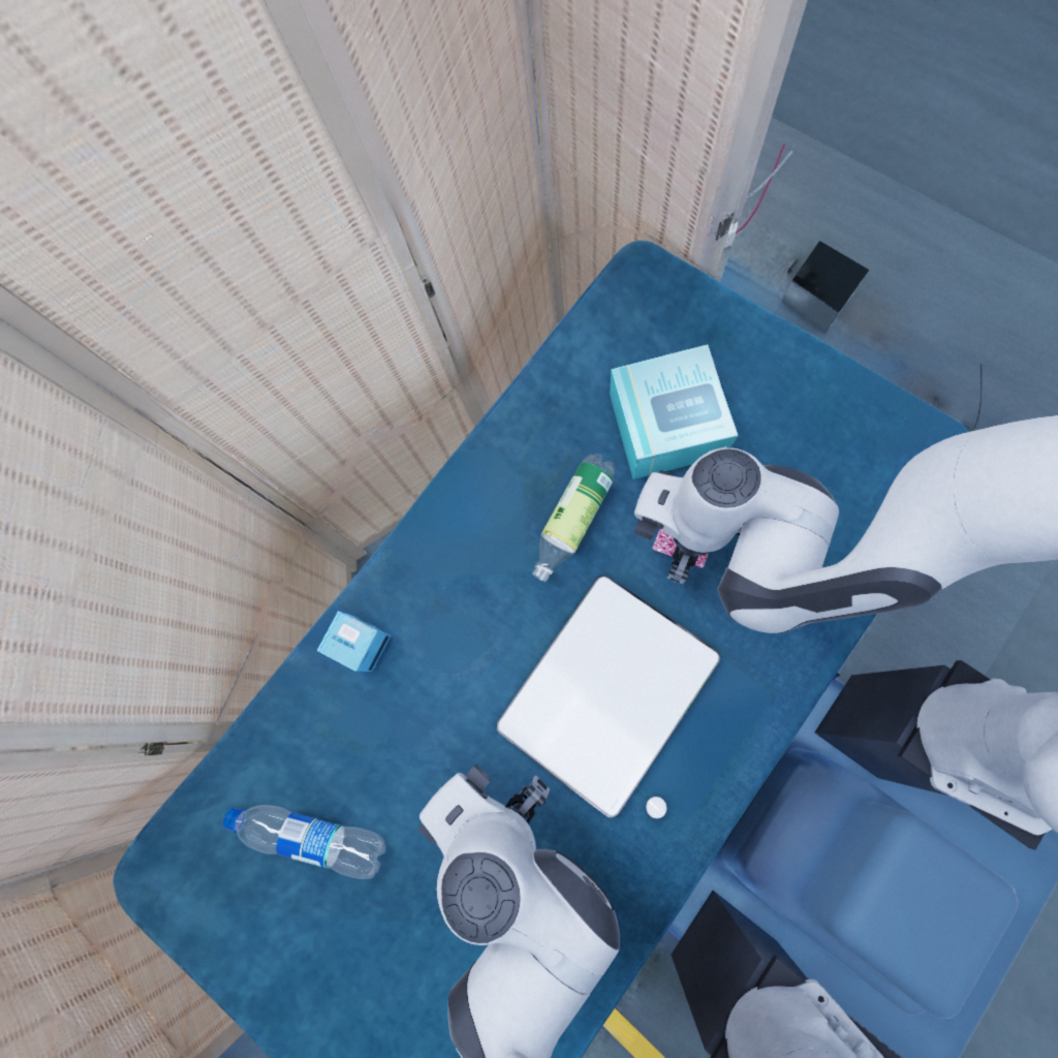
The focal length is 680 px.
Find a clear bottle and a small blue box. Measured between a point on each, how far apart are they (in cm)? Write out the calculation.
Clear bottle: at (564, 525), depth ≈ 105.2 cm
Small blue box: at (352, 645), depth ≈ 100.6 cm
Gap across the image ≈ 36.2 cm
Depth gap = 105.2 - 100.6 = 4.6 cm
Straight-line distance = √(gap across the image² + depth gap²) = √(36.2² + 4.6²) = 36.5 cm
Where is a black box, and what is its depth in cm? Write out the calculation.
Position in the image: (834, 284)
Edge pixels: (799, 269), (847, 301)
Apparent size = √((847 - 799)² + (301 - 269)²) = 58 px
Actual size ≈ 16.0 cm
Distance from the camera = focal length × actual size / apparent size = 680 × 16.0 / 58 = 187.6 cm
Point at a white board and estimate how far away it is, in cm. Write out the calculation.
Position in the image: (629, 679)
Edge pixels: (553, 774), (663, 613)
Apparent size = √((663 - 553)² + (774 - 613)²) = 195 px
Actual size ≈ 29.5 cm
Distance from the camera = focal length × actual size / apparent size = 680 × 29.5 / 195 = 102.9 cm
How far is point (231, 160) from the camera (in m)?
0.773
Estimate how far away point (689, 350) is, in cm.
107.2
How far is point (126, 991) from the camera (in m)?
1.317
